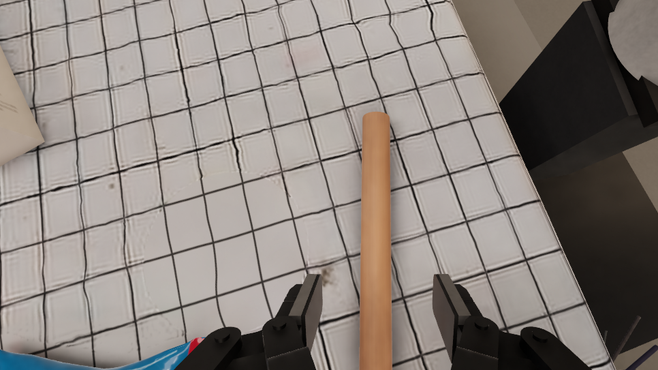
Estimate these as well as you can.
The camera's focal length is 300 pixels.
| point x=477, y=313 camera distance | 0.116 metres |
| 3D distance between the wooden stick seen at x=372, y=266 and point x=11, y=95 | 0.391 metres |
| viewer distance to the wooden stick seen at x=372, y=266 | 0.236 metres |
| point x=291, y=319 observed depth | 0.116 metres |
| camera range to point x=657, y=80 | 0.239 metres |
